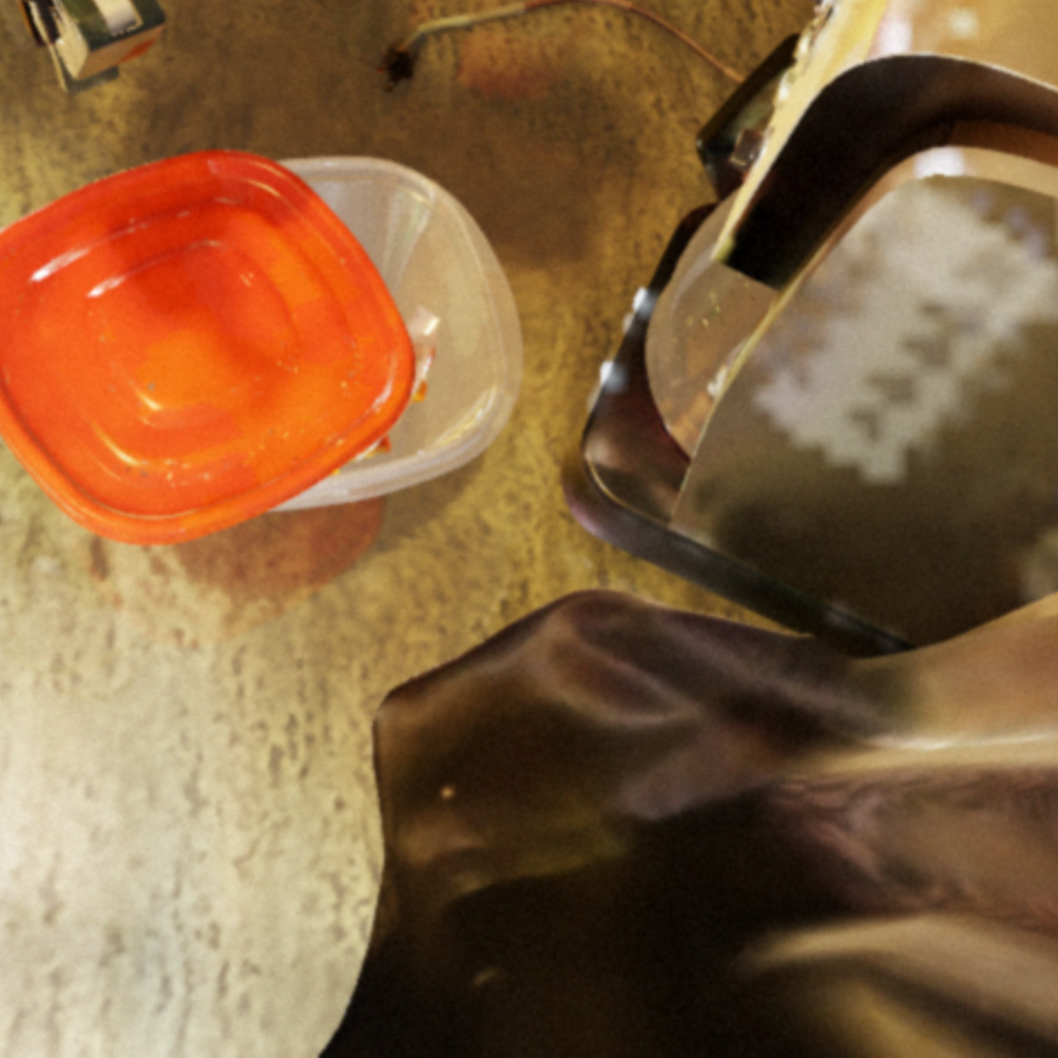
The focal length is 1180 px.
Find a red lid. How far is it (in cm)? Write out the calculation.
Location: (266, 351)
Edges: (0, 436), (365, 253)
Apparent span = √((365 − 0)² + (436 − 253)²) = 408 px
Actual span ≈ 15.8 cm
Depth = focal length × actual span / apparent span = 1180 × 15.8 / 408 = 45.7 cm
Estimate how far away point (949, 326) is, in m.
0.352
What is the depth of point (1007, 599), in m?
0.487
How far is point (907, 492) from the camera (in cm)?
44.4
